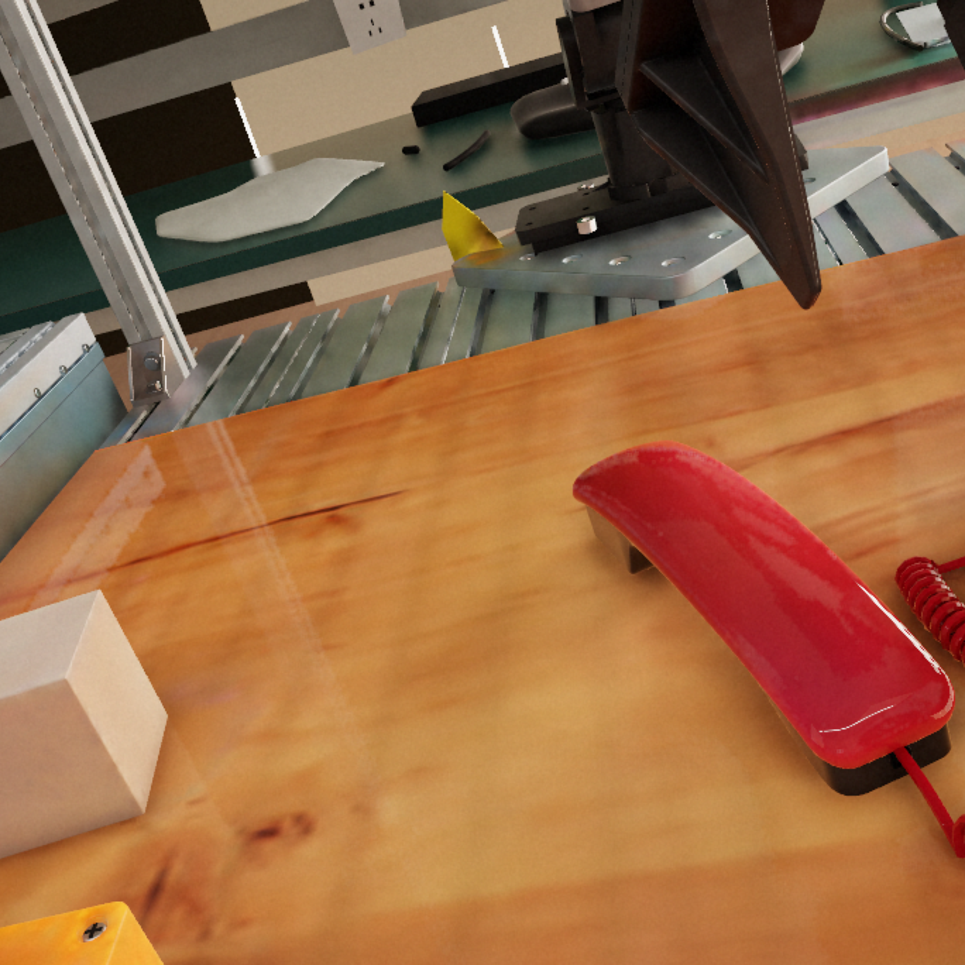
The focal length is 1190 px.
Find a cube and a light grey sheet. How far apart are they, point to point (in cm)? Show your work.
Cube: at (67, 737), depth ≈ 39.2 cm
Light grey sheet: at (280, 188), depth ≈ 142.2 cm
Gap in the image plane ≈ 50.3 cm
Depth gap = 142.2 - 39.2 = 103.0 cm
Total distance = sqrt(gap in the image plane^2 + depth gap^2) = sqrt(50.3^2 + 103.0^2) = 114.6 cm
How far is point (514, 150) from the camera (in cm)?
125.9
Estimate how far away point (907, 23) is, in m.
1.22
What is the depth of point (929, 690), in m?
0.32
